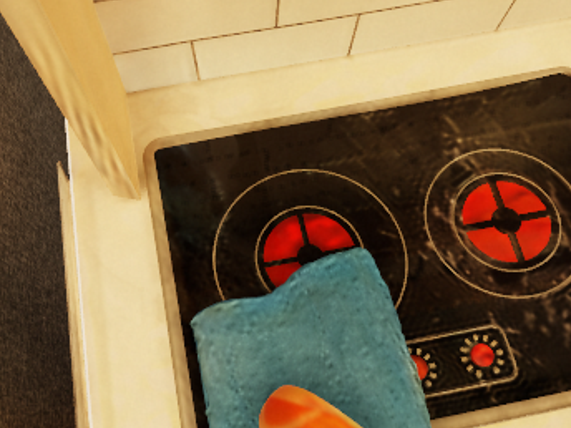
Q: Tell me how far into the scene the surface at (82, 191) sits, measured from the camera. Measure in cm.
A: 30.1 cm
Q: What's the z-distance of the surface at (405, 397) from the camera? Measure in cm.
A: 25.5 cm
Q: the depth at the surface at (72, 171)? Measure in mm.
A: 306 mm
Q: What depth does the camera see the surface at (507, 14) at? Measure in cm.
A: 35.3 cm
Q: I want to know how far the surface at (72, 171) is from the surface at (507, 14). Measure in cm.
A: 28.7 cm
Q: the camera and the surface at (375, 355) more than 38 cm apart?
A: No
